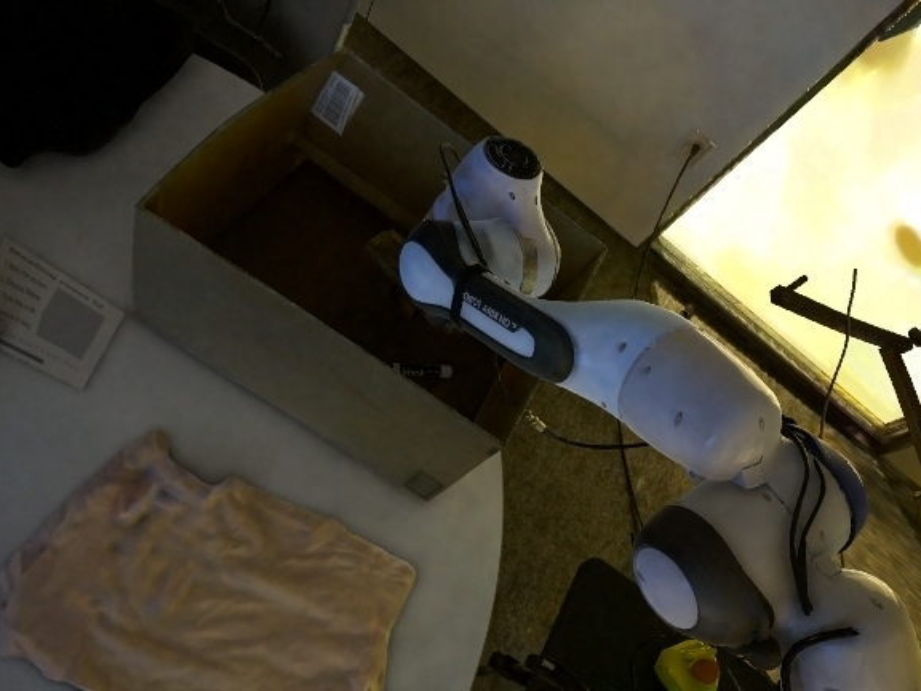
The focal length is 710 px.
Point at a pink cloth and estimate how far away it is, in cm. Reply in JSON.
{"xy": [298, 611], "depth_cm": 86.0}
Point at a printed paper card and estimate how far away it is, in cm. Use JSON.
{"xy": [71, 319], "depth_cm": 88.0}
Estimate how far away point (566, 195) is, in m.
2.44
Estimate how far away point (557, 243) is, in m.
0.80
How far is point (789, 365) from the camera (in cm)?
252.4
